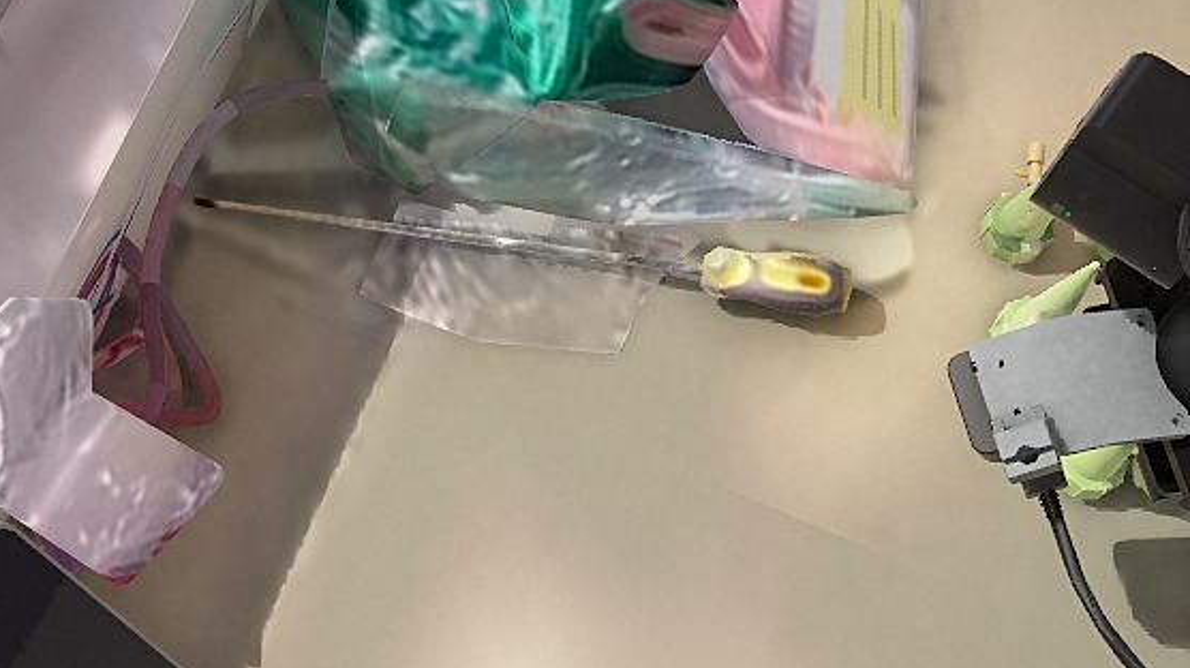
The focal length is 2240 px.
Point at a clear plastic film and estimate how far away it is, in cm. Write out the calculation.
Pixel: (493, 294)
Endpoints: (364, 277), (637, 315)
Size in the image = sqrt((637 - 364)^2 + (315 - 277)^2) = 276 px
Real size ≈ 12.7 cm
Distance = focal length * real size / size in the image = 2240 * 12.7 / 276 = 103.1 cm
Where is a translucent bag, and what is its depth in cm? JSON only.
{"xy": [50, 457], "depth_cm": 83.2}
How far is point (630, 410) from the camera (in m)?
1.02
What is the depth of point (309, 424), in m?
1.01
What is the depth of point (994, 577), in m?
1.00
